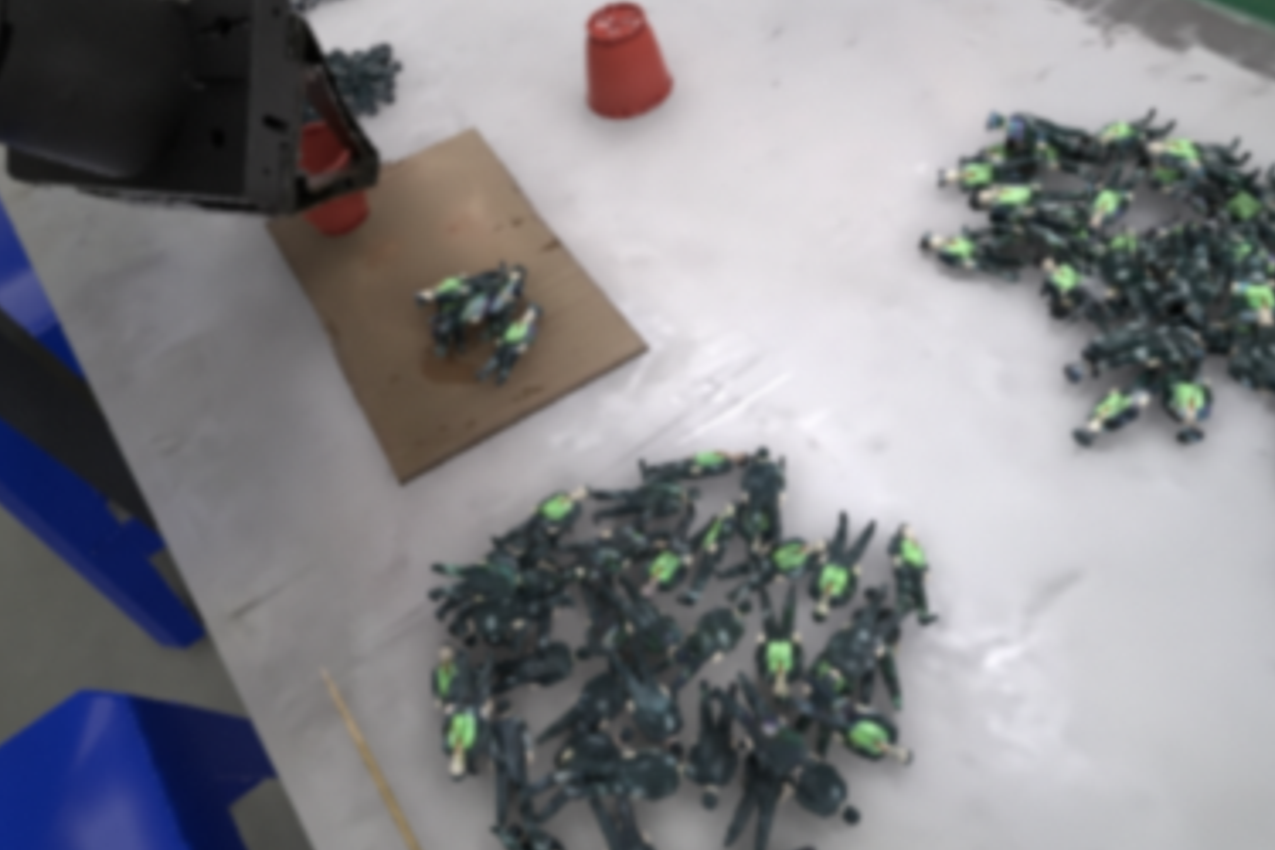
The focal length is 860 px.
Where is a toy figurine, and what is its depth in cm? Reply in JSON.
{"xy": [963, 249], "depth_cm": 29.2}
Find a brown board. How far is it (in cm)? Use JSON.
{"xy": [430, 239], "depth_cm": 35.2}
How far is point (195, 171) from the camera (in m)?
0.260
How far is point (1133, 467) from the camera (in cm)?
25.0
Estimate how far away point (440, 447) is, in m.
0.298
